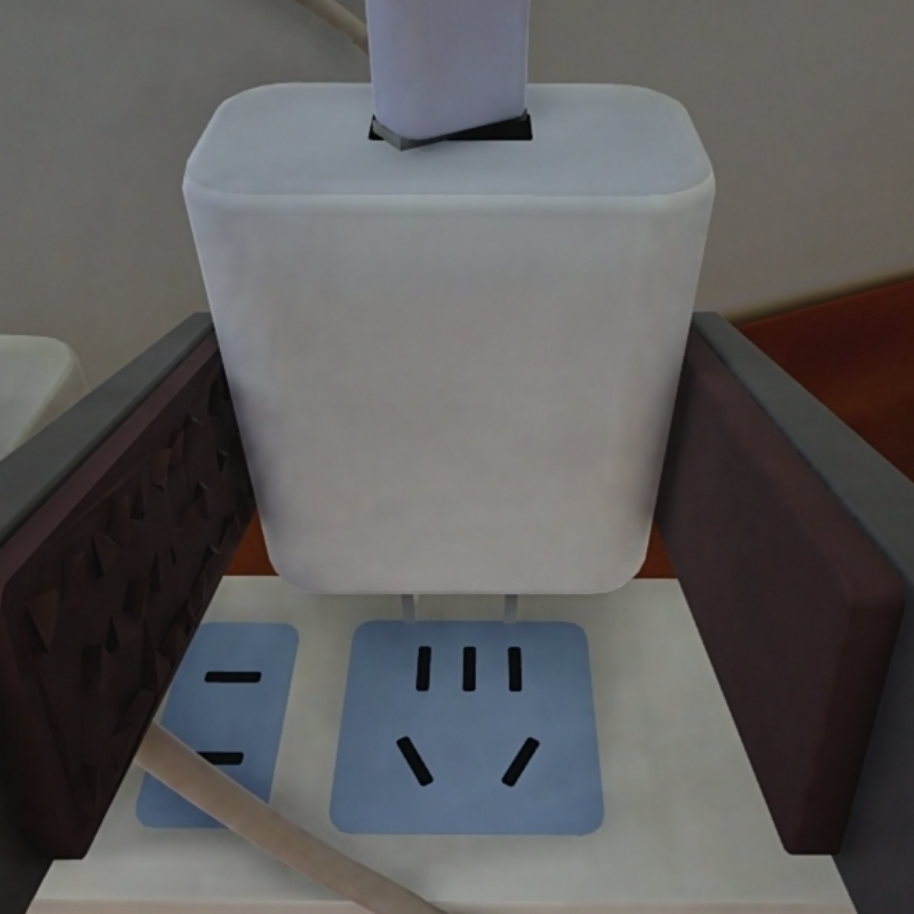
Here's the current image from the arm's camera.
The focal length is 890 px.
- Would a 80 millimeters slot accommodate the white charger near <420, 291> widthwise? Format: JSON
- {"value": true}
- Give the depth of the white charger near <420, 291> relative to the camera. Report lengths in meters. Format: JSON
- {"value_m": 0.070}
